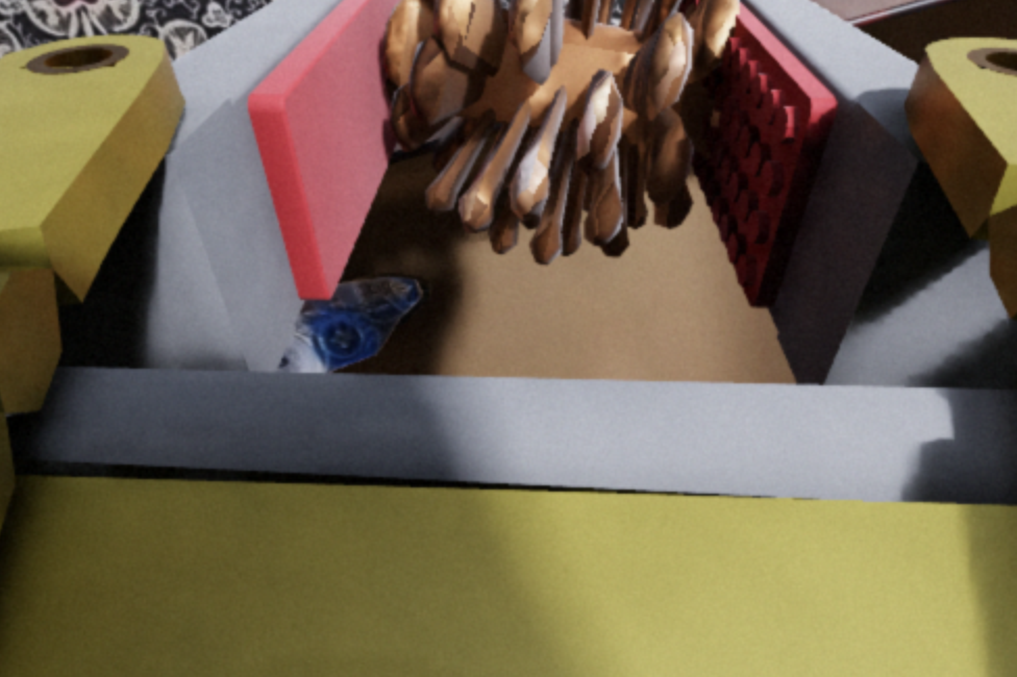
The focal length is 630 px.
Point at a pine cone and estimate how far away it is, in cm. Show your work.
Position in the image: (640, 111)
Edge pixels: (387, 22), (701, 80)
Size in the image = sqrt((701 - 387)**2 + (80 - 22)**2) = 319 px
Physical size ~ 3.9 cm
Distance from the camera = focal length * physical size / size in the image = 630 * 3.9 / 319 = 7.7 cm
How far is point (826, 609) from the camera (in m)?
0.02
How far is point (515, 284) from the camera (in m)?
0.27
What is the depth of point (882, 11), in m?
0.14
